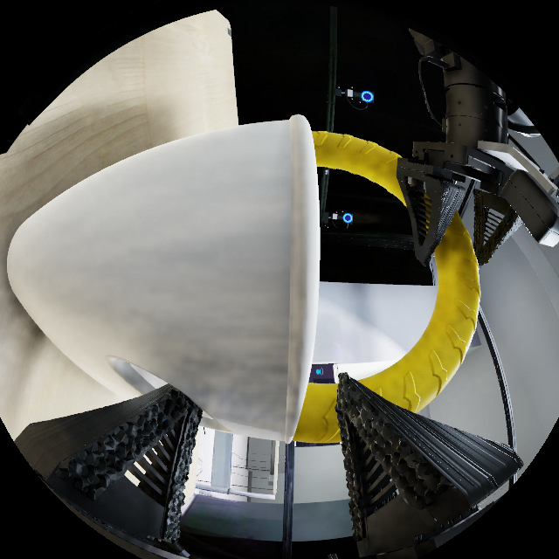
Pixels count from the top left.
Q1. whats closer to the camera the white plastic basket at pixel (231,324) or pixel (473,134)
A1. the white plastic basket at pixel (231,324)

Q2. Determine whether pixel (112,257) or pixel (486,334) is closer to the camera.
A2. pixel (112,257)

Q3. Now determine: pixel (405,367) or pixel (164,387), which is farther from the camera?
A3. pixel (405,367)

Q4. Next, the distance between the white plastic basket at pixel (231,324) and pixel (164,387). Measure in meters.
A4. around 0.058 m

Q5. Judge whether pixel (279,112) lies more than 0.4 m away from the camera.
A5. yep

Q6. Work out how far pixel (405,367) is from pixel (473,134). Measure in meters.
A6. around 0.173 m

